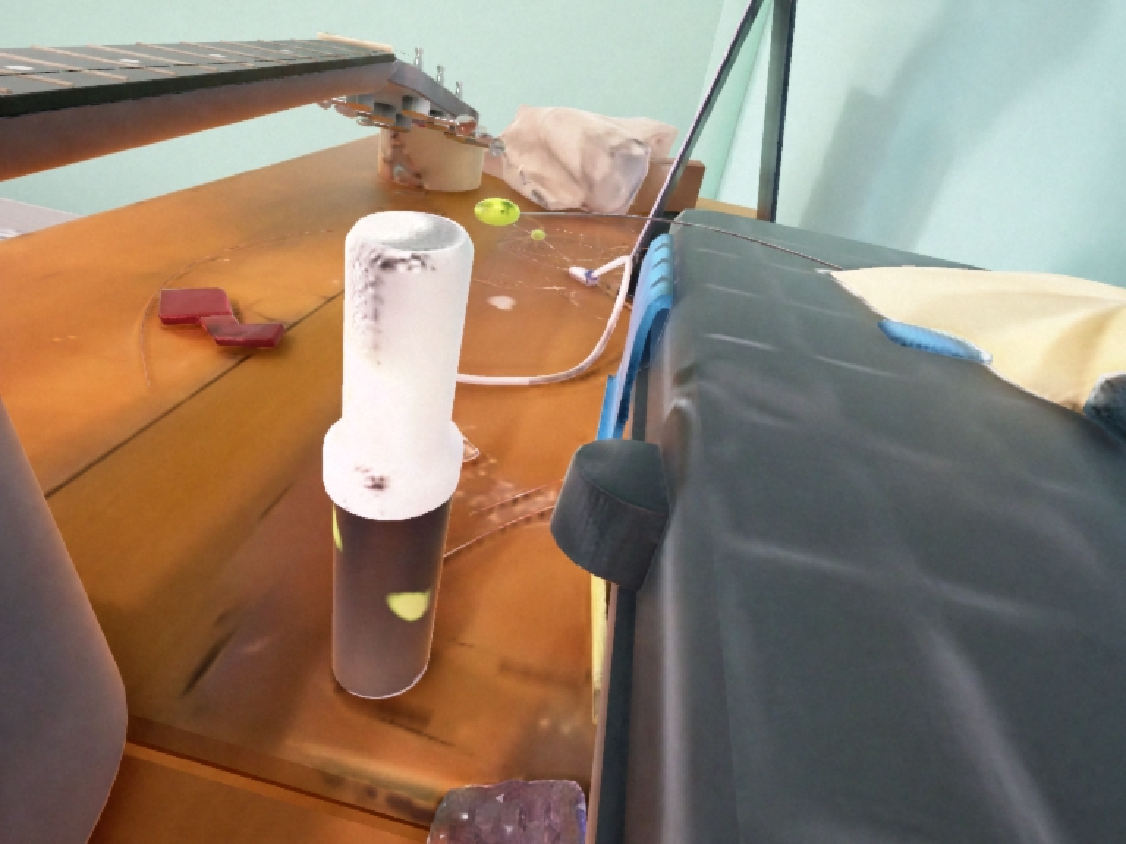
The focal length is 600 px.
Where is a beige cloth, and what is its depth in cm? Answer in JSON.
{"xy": [544, 164], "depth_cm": 53.1}
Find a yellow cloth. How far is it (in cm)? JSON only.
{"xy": [1060, 318], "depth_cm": 10.3}
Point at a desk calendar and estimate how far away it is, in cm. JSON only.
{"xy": [786, 46], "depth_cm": 29.4}
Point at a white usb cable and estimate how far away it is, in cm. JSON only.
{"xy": [588, 274], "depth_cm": 38.4}
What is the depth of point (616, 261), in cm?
34.8
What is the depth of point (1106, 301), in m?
0.11
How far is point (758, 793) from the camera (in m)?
0.04
